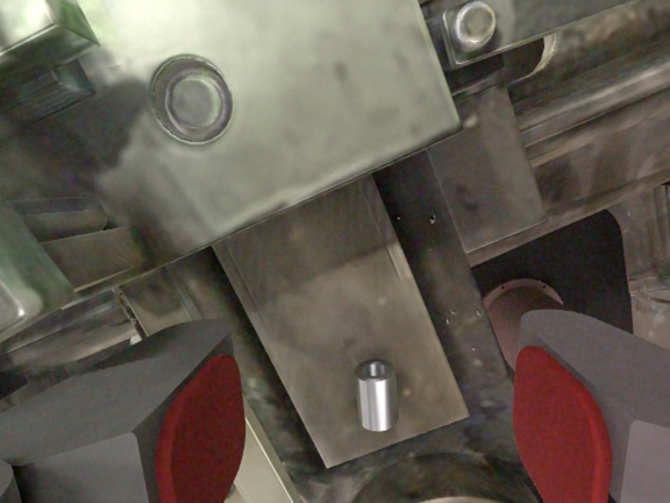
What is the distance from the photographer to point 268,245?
0.428 ft

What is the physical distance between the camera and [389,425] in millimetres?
124

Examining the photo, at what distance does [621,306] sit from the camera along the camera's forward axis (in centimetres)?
71.2

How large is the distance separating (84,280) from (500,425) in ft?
0.55

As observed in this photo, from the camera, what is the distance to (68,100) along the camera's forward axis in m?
0.08

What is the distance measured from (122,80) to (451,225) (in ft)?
0.37

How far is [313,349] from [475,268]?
66.8 cm

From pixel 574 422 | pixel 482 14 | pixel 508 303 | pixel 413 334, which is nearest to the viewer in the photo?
pixel 574 422

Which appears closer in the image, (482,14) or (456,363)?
(482,14)

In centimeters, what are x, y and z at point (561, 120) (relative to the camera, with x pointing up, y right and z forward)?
(5.4, 9.4, 13.6)

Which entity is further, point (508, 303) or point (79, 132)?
point (508, 303)

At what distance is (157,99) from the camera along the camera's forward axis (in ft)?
0.28

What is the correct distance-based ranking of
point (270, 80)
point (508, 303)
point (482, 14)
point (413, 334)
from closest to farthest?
point (270, 80), point (482, 14), point (413, 334), point (508, 303)

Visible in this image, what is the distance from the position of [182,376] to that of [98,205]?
0.155ft

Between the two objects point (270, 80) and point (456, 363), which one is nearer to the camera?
point (270, 80)

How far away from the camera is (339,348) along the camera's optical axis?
13.6 centimetres

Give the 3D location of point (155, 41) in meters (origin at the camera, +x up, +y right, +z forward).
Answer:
(0.047, -0.039, 0.081)

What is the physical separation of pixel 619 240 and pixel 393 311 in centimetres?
80.5

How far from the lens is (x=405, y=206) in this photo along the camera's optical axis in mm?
138

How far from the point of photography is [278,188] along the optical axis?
8.6 cm

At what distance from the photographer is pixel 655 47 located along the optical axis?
138mm

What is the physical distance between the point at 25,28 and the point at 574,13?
0.15 metres

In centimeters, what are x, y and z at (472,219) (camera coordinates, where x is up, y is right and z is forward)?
(1.3, 5.7, 13.8)
